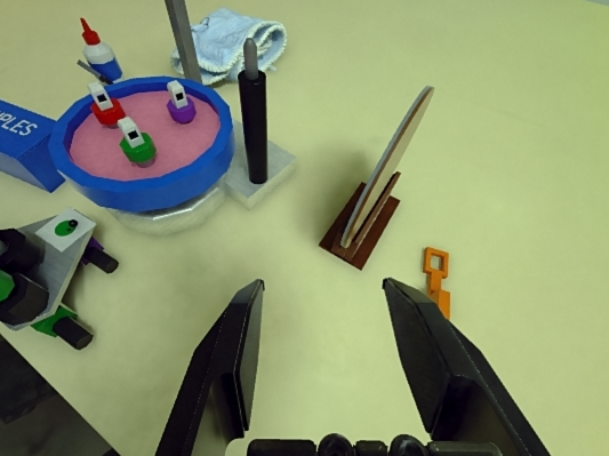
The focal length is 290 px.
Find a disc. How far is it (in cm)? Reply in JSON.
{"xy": [376, 176], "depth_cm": 18.5}
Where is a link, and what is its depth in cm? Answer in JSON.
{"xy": [437, 276], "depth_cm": 28.0}
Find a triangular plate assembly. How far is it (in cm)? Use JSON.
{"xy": [43, 281], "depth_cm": 22.5}
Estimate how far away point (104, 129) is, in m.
0.276
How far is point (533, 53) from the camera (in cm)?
54.6
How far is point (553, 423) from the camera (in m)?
0.225
